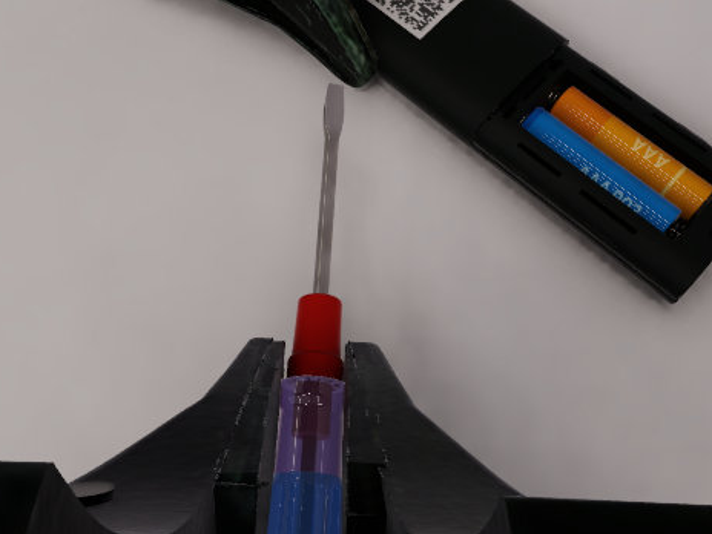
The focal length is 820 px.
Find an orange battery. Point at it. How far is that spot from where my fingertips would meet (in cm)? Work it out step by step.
Where the fingertips would meet: pixel (315, 337), depth ≈ 14.2 cm
Orange battery: pixel (634, 154), depth ≈ 20.1 cm
Forward = object depth - fingertip depth = 20.1 - 14.2 = 5.9 cm
Right of the fingertips ≈ 7.5 cm
Down from the fingertips ≈ -3.5 cm
Distance = √(forward² + right² + down²) = √(5.9² + 7.5² + (-3.5)²) = 10.2 cm
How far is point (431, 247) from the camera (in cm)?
20.6
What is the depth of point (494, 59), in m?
0.210
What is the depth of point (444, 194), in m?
0.212
